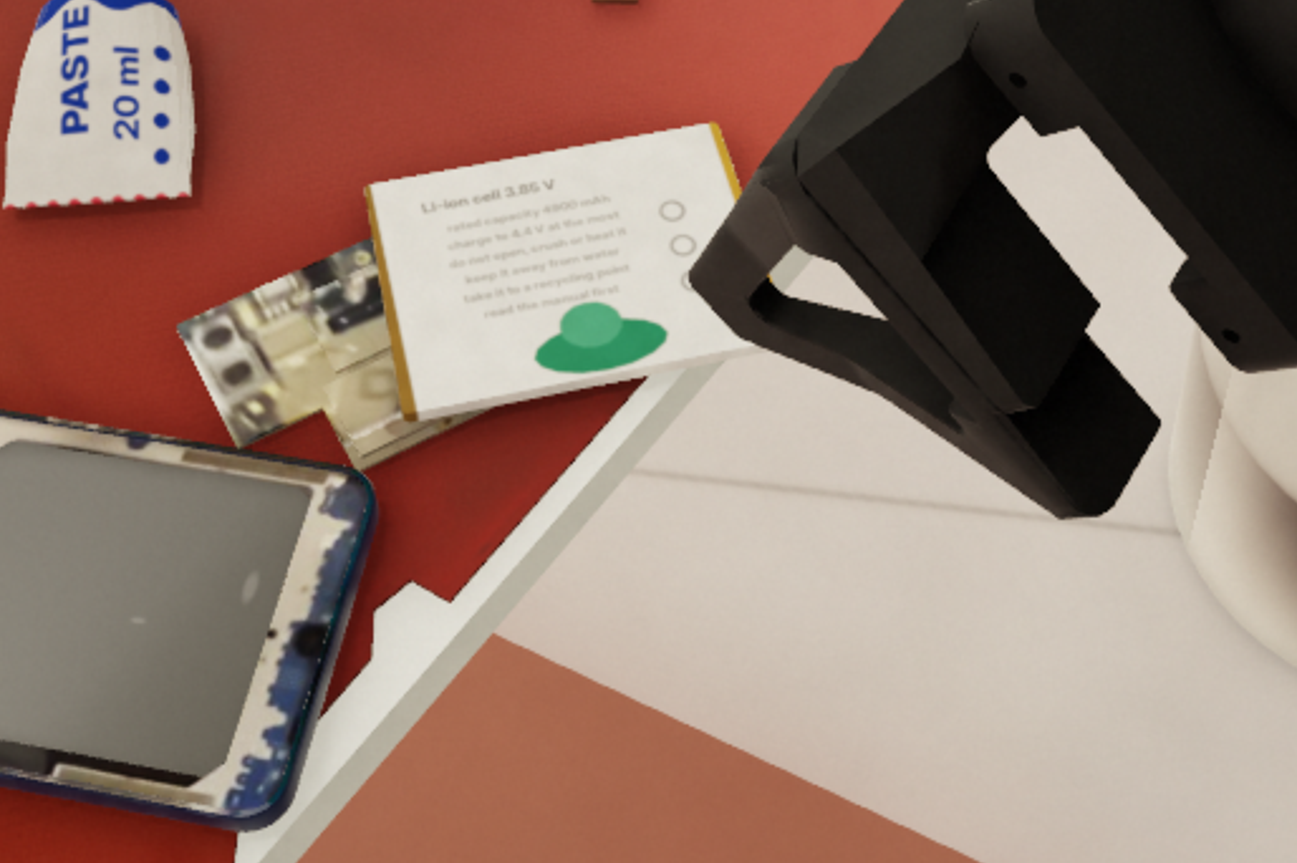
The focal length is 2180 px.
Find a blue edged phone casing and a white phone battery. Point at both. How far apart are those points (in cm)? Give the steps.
Blue edged phone casing: at (66, 543), depth ≈ 44.7 cm
White phone battery: at (548, 261), depth ≈ 48.9 cm
Offset across the image ≈ 11.2 cm
Depth offset = 48.9 − 44.7 = 4.2 cm
Distance = √(offset across the image² + depth offset²) = √(11.2² + 4.2²) = 12.0 cm
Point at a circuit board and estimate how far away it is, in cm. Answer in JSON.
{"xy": [296, 319], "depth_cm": 48.7}
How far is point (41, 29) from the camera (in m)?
0.520
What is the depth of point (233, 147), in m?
0.521
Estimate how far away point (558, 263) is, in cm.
48.9
